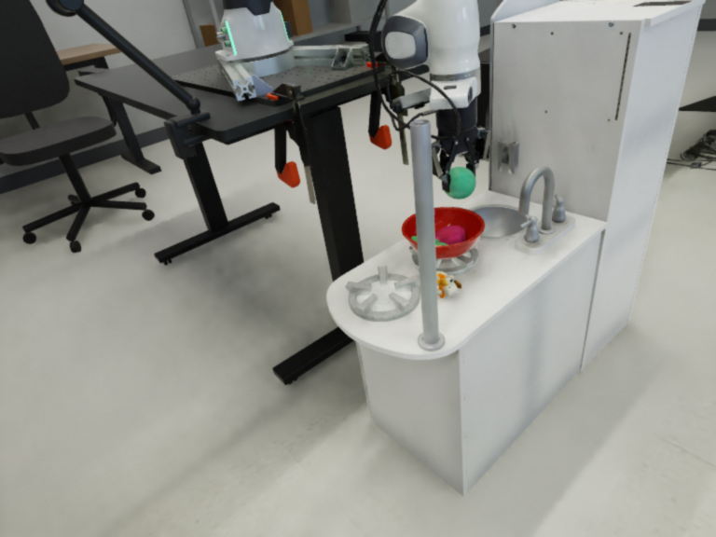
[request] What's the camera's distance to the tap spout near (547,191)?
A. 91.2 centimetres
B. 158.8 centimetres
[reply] A
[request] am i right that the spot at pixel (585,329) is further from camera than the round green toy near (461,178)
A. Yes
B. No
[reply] A
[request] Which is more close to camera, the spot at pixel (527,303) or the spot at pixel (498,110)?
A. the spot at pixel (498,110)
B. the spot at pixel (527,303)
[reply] B
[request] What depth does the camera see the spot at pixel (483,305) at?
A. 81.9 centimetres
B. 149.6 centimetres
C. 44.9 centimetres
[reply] A
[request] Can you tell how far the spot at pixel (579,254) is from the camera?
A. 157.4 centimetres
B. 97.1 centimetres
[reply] B
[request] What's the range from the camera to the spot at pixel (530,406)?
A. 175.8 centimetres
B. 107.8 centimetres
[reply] B
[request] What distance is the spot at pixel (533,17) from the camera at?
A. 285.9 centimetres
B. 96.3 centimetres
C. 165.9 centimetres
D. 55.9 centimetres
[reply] B
